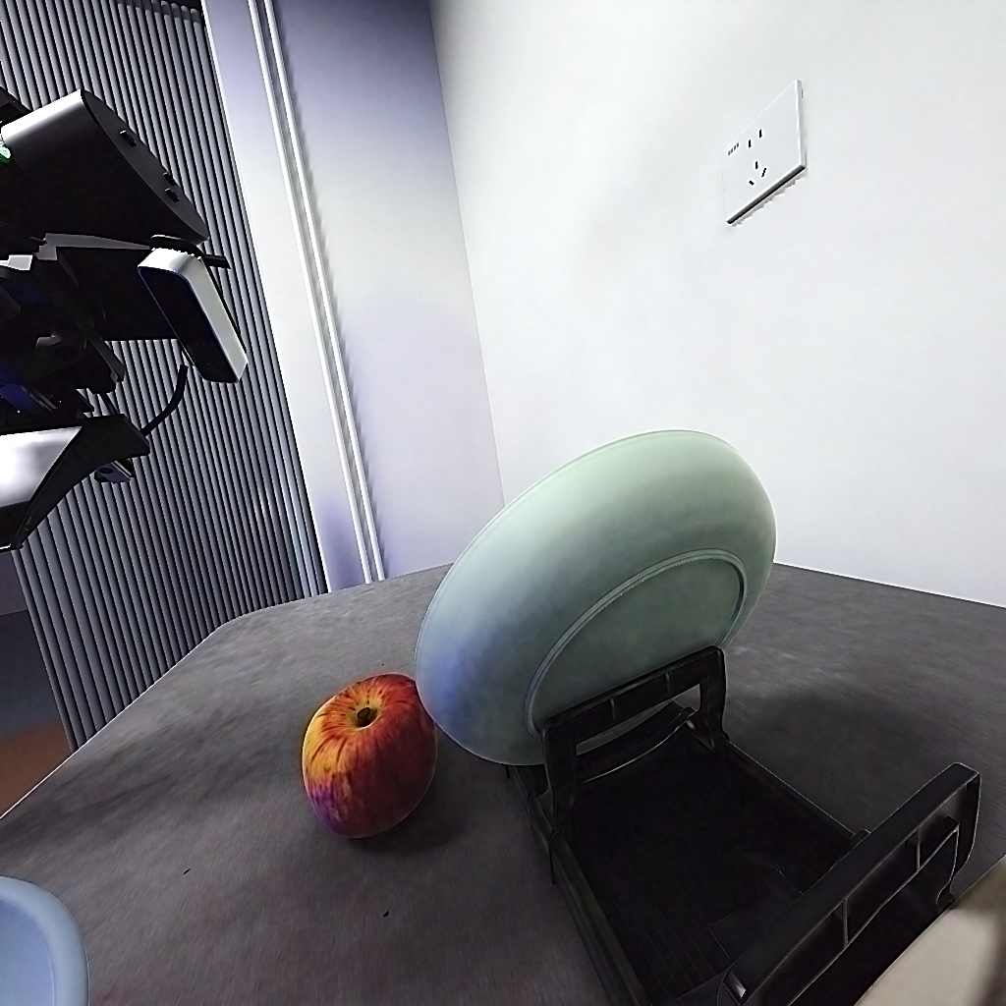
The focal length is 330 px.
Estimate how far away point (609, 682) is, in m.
0.148
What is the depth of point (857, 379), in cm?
35.2
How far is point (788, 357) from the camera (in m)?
0.404
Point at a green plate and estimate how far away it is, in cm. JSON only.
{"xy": [545, 627], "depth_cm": 11.0}
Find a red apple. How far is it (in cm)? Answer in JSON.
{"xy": [347, 790], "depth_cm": 15.8}
